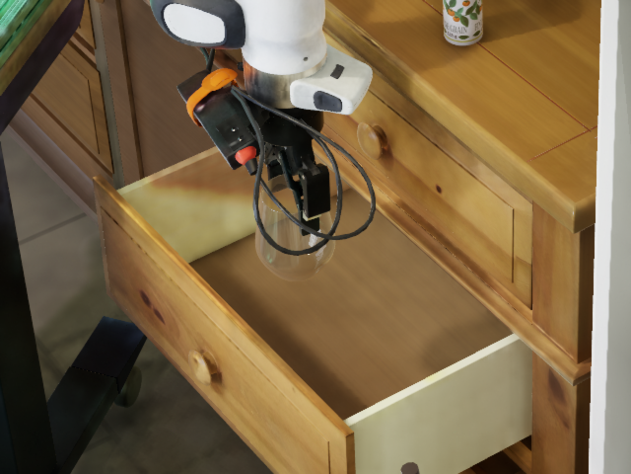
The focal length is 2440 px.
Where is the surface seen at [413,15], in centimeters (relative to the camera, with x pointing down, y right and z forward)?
(-23.7, 10.5, 261.2)

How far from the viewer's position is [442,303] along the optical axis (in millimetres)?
2966

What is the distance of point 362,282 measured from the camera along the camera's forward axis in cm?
300.0

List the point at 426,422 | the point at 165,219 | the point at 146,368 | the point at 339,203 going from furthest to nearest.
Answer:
1. the point at 146,368
2. the point at 165,219
3. the point at 426,422
4. the point at 339,203

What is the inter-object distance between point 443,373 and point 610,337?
4.013 feet

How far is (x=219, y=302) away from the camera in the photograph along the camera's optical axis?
107.71 inches

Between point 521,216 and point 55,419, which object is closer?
point 521,216

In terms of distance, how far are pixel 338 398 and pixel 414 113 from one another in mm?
376

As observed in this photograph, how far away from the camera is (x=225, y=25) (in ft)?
8.059

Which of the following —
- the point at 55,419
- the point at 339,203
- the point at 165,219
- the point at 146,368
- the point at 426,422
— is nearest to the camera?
the point at 339,203

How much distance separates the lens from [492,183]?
8.497 feet

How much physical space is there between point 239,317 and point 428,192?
0.828 feet

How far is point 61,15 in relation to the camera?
9.440 feet

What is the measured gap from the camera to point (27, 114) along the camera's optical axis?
3791 mm

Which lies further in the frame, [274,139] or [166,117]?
[166,117]

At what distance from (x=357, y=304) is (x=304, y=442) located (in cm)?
34.9

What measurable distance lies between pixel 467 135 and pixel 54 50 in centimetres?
62.1

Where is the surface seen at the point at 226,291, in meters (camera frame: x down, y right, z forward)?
(0.067, -0.110, 2.996)

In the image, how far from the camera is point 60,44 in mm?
2892

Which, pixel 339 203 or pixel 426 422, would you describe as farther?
pixel 426 422

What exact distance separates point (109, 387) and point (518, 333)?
80.5 centimetres

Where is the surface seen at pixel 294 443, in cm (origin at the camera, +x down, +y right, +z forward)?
(22.7, -2.3, 268.3)

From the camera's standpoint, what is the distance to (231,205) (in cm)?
302.8
